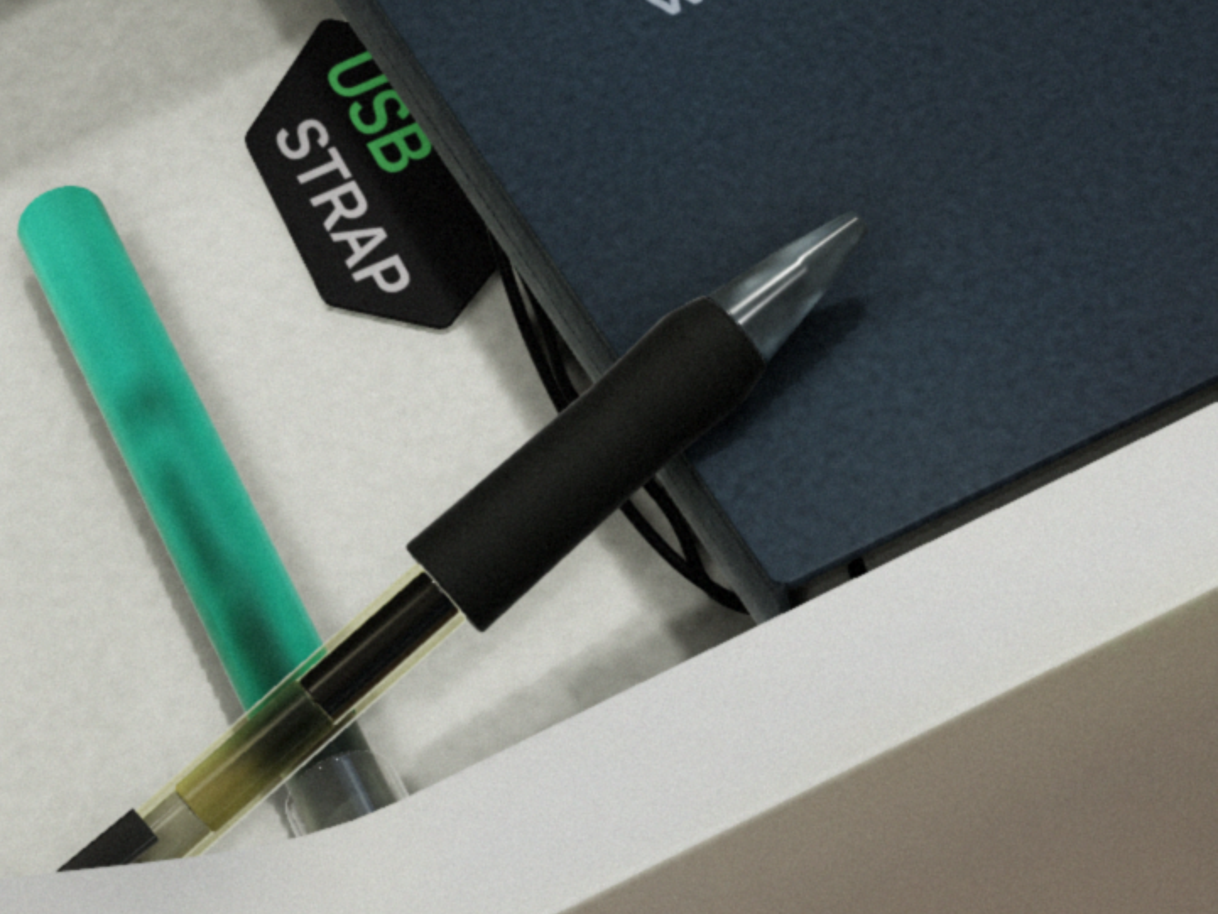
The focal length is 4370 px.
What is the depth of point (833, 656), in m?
0.355
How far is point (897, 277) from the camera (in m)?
0.435
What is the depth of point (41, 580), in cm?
46.7
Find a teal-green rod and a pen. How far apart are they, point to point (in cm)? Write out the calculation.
Teal-green rod: pixel (252, 607), depth ≈ 44.5 cm
Pen: pixel (620, 436), depth ≈ 42.1 cm
Offset across the image ≈ 4.0 cm
Depth offset = 44.5 - 42.1 = 2.4 cm
Total distance = √(offset across the image² + depth offset²) = √(4.0² + 2.4²) = 4.7 cm
